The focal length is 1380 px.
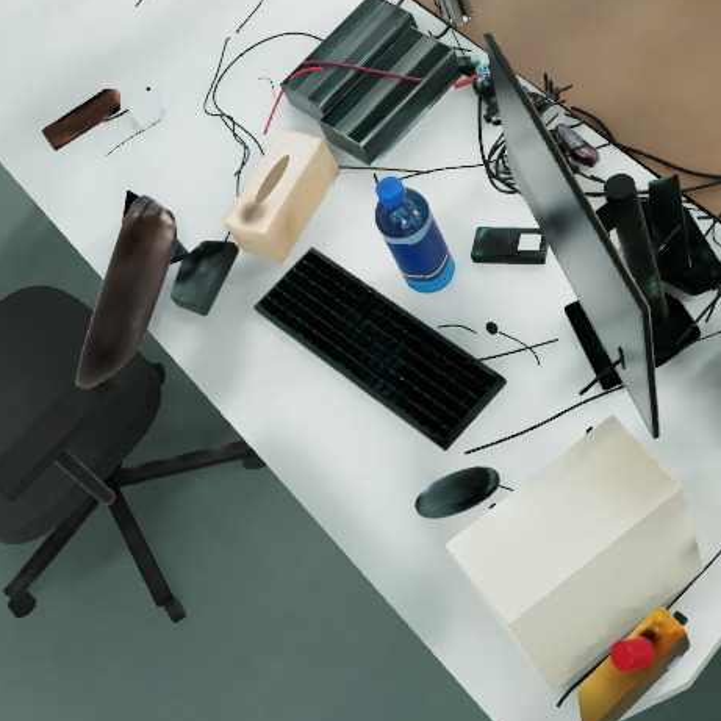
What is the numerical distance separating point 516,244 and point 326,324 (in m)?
0.33

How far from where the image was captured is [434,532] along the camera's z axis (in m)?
2.03

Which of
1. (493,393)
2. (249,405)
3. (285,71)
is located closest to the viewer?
(493,393)

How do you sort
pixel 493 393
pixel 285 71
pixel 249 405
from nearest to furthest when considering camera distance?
pixel 493 393 → pixel 249 405 → pixel 285 71

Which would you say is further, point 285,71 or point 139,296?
point 285,71

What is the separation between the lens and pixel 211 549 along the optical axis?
2991mm

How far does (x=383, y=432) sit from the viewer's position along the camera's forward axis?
214.2 centimetres

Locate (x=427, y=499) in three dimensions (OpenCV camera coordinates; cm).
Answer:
(9.9, 20.3, 201.9)

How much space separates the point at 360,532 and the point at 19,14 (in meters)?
1.47

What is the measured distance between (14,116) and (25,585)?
3.227 feet

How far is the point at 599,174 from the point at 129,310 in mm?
815

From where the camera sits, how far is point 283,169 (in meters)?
2.35

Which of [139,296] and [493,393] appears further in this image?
[139,296]

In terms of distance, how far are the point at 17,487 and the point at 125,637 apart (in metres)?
0.70

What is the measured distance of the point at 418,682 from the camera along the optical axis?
269.4 cm

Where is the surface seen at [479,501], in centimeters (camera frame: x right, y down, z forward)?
(17.4, 20.6, 201.7)

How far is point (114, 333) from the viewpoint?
7.653ft

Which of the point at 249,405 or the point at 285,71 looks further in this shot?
the point at 285,71

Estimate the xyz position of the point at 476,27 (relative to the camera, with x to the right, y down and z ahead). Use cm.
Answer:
(21.0, -60.3, 250.2)

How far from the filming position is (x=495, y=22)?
98.18 inches

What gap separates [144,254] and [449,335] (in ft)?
1.86

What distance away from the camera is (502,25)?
2.48 metres

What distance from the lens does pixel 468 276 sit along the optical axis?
2.24 meters
